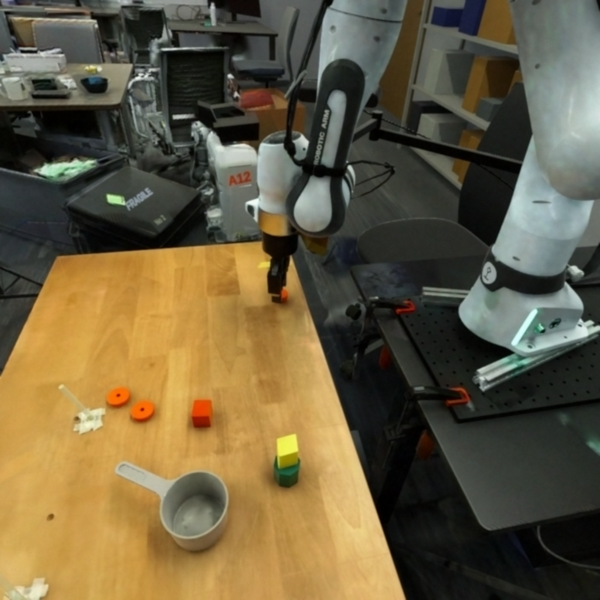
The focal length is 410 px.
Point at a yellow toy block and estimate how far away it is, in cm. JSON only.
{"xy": [290, 453], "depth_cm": 56.8}
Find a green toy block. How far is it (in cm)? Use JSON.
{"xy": [288, 478], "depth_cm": 58.3}
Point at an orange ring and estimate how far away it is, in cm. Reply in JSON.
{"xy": [142, 413], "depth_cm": 67.9}
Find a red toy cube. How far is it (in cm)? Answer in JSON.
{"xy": [201, 413], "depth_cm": 65.7}
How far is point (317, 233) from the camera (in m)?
0.661
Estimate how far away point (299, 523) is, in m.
0.565
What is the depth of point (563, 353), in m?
0.743
